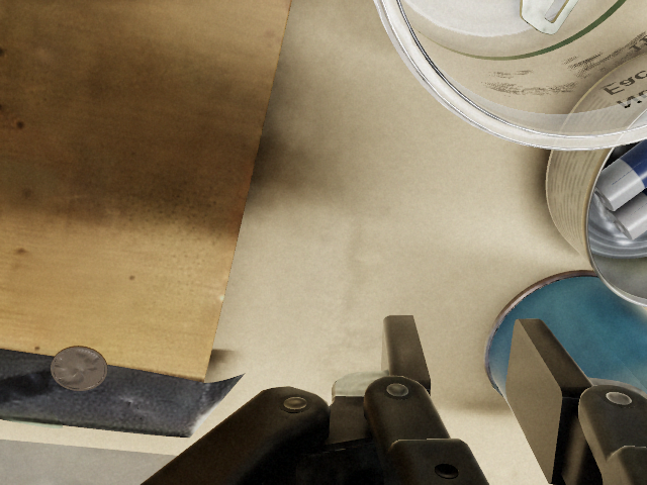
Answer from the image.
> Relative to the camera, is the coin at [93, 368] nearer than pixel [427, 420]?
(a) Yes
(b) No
(b) No
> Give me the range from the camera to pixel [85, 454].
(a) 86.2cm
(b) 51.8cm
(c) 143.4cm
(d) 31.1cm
(c) 143.4cm
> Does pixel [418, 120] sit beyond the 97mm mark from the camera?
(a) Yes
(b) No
(a) Yes
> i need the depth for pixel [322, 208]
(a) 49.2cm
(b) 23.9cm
(b) 23.9cm
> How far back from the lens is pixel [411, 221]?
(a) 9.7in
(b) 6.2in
(a) 9.7in
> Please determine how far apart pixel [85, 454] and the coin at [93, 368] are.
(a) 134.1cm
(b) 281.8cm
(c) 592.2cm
(a) 134.1cm
